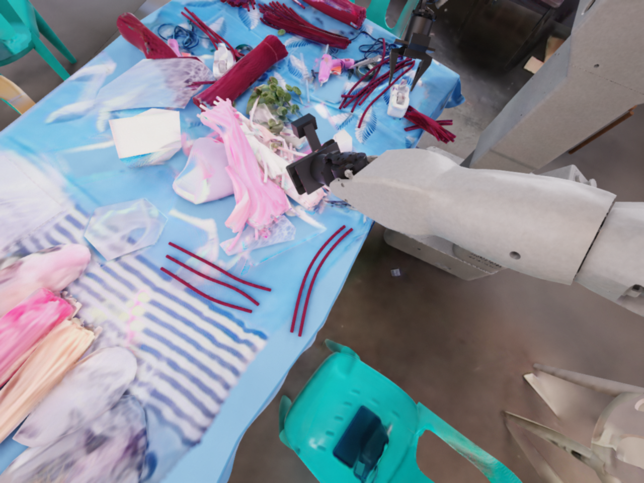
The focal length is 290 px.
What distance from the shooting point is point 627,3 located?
1.613 feet

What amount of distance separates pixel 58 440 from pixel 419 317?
1.318 m

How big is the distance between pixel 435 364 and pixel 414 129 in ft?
3.543

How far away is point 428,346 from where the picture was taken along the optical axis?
1.397 m

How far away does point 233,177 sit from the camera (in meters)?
0.693

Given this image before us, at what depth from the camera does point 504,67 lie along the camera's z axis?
76.23 inches

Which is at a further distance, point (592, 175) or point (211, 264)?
point (592, 175)

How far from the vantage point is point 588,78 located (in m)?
0.611

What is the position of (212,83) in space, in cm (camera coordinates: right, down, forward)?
(-30.4, -43.9, 80.7)

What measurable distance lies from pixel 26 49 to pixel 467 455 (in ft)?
7.322

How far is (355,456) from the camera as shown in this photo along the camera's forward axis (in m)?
0.902

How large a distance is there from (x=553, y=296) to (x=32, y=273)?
2055mm

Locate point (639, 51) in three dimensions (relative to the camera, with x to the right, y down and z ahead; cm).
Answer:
(58.7, -35.2, 53.9)

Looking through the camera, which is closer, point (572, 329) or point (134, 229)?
point (134, 229)

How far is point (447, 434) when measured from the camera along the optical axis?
80.8 centimetres

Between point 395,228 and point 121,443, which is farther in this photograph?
point 121,443

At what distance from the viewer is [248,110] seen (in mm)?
830
